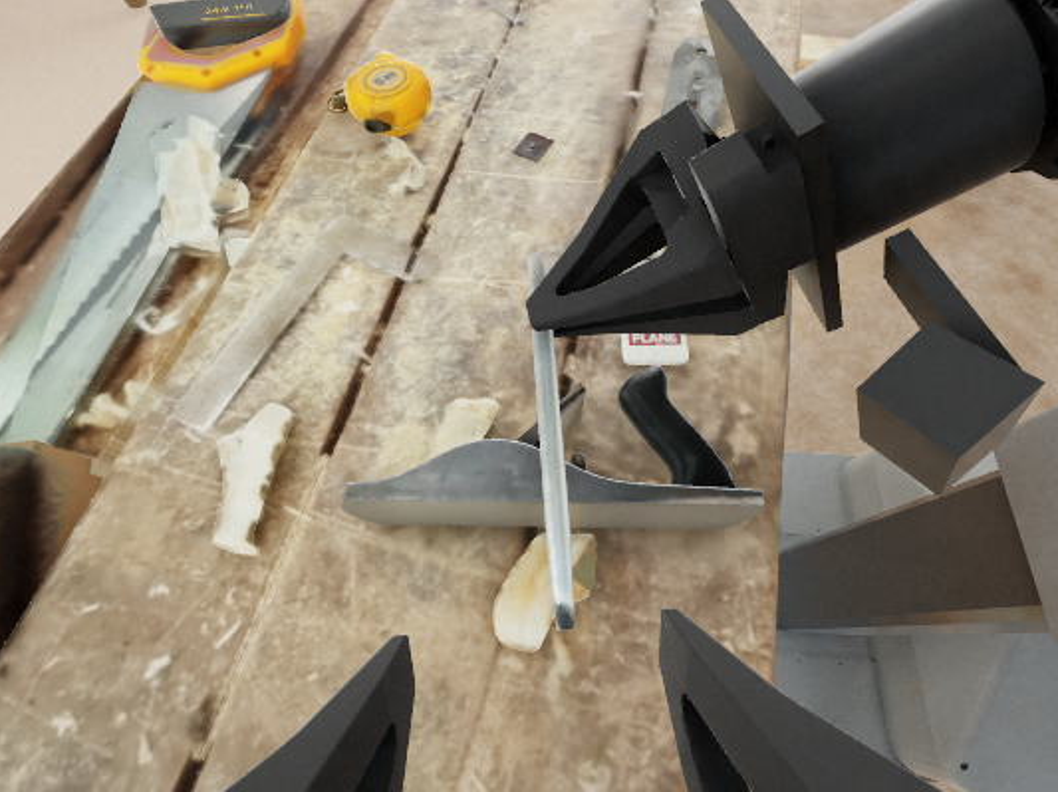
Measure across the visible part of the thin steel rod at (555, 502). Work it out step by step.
Physical size ~ 10.5 cm
Edges: (544, 331), (565, 631)
Apparent size = sqrt((565 - 544)**2 + (631 - 331)**2) = 301 px
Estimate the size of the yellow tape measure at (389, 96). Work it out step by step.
Physical size ~ 7.0 cm
Edges: (349, 76), (426, 115)
Apparent size = sqrt((426 - 349)**2 + (115 - 76)**2) = 86 px
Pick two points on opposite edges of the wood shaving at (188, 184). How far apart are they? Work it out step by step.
Physical size ~ 5.9 cm
Edges: (159, 189), (233, 178)
Apparent size = sqrt((233 - 159)**2 + (189 - 178)**2) = 75 px
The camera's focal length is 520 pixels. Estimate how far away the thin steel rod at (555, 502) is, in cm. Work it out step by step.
Distance from the camera = focal length * physical size / apparent size = 520 * 10.5 / 301 = 18.1 cm
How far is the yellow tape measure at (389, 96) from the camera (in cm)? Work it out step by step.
Distance from the camera = focal length * physical size / apparent size = 520 * 7.0 / 86 = 42.3 cm
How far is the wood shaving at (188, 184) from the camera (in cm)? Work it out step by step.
Distance from the camera = focal length * physical size / apparent size = 520 * 5.9 / 75 = 40.9 cm
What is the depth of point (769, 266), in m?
0.16
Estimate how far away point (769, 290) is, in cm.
17.2
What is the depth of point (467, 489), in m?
0.26
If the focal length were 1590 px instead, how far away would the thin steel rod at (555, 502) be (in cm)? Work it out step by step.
Distance from the camera = focal length * physical size / apparent size = 1590 * 10.5 / 301 = 55.5 cm
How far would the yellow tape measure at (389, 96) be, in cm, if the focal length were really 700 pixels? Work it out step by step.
Distance from the camera = focal length * physical size / apparent size = 700 * 7.0 / 86 = 57.0 cm
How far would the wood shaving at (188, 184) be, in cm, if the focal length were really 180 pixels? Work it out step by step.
Distance from the camera = focal length * physical size / apparent size = 180 * 5.9 / 75 = 14.2 cm
